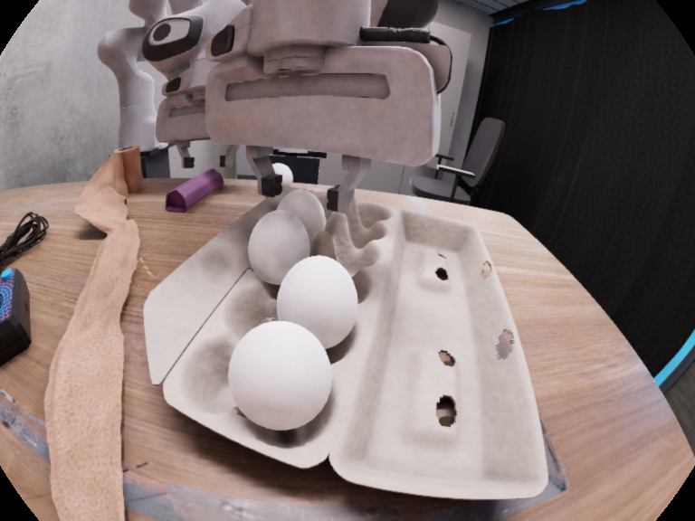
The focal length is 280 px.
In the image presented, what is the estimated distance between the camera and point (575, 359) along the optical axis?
18.4 cm

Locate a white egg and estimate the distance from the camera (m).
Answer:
(281, 237), 0.171 m

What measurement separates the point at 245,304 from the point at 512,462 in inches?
7.18

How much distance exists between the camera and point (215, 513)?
80 millimetres

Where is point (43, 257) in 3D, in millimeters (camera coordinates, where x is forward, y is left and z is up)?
(194, 374, 4)

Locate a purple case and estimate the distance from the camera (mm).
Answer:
(208, 181), 373 mm

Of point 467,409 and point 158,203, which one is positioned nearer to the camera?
point 467,409

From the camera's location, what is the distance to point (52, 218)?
10.61 inches

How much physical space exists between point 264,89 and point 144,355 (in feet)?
0.684

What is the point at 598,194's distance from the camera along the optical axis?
110.5cm

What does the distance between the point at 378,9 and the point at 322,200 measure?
0.738 feet

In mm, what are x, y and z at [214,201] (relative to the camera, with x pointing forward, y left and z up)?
(363, 192, 85)

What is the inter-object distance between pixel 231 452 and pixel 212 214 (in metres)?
0.291

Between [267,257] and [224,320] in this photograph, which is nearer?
[224,320]

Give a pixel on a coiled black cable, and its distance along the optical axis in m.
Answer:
(33, 238), 0.195 m

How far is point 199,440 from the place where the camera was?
11.1cm

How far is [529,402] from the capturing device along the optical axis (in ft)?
0.378

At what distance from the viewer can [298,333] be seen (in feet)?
0.320

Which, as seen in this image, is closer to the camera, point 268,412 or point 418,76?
point 268,412

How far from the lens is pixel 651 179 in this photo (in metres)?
0.725

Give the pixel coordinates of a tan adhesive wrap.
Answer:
(98,383)
